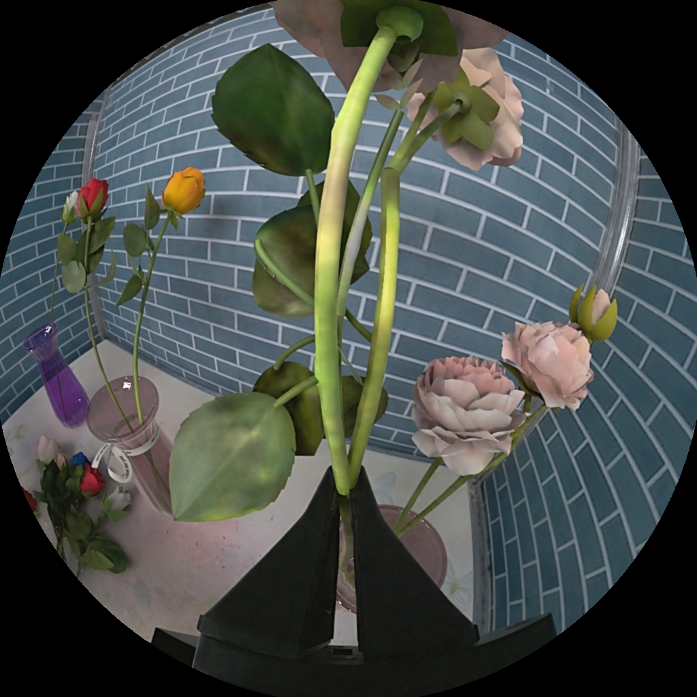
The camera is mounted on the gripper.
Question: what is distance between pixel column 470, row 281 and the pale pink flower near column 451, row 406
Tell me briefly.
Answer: Approximately 25.6 cm.

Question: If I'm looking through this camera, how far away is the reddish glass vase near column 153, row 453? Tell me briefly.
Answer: Depth: 20.1 cm.

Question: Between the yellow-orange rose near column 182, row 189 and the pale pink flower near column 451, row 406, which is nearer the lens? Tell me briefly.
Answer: The pale pink flower, I think.

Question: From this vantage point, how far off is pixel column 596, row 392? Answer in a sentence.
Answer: That's 22.5 cm.

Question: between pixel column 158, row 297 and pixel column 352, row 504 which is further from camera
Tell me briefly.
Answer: Probably pixel column 158, row 297.

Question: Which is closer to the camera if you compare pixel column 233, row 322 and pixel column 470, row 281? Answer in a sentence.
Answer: I'd say pixel column 470, row 281.

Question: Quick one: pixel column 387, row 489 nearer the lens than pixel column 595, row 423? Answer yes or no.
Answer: No

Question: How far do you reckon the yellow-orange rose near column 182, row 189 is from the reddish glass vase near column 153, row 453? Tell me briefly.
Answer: Roughly 31.7 cm.

